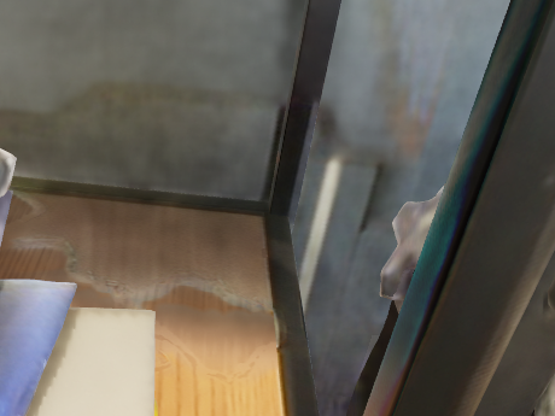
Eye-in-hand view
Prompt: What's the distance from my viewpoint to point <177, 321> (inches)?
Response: The distance from the camera to point <177, 321> is 15.3 in.

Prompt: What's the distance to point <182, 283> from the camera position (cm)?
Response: Measured from the camera, point <182, 283> is 42.5 cm away.

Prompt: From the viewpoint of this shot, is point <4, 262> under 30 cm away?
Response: no

